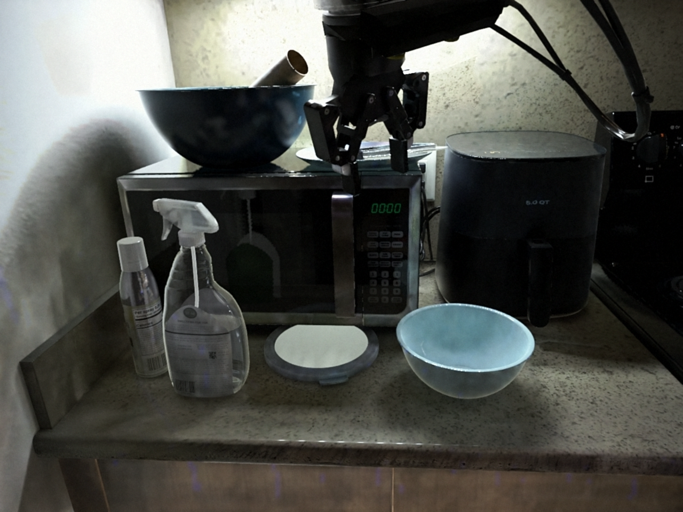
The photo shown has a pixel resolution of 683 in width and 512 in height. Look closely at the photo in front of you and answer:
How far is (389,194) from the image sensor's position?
2.365 feet

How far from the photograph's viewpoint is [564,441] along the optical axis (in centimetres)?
57.9

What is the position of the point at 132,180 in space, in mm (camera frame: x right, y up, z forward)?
(-328, 118, 755)

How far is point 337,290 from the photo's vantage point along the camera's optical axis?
0.741m

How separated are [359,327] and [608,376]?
38.1 centimetres

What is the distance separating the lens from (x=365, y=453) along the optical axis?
58.2cm

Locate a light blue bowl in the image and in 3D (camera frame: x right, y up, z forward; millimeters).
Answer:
[477,361], at (204, -159, 721)

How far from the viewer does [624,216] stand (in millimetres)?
936

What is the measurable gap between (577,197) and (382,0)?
0.527 metres

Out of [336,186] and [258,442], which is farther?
[336,186]

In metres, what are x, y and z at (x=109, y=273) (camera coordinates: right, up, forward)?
(-0.379, -0.029, 0.785)

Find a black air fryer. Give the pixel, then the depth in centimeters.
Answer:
[515, 177], 76.6 centimeters

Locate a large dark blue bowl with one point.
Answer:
[233, 142]

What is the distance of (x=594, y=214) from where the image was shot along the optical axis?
799mm

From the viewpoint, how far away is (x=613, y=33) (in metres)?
0.283

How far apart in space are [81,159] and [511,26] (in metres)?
0.818

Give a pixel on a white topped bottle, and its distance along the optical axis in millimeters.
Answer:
(143, 316), 691 millimeters

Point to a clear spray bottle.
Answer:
[211,327]

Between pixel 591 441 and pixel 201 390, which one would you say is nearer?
pixel 591 441

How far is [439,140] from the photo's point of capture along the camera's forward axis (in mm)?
1034

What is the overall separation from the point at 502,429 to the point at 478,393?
5.1 cm

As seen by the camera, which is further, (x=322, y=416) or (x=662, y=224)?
(x=662, y=224)
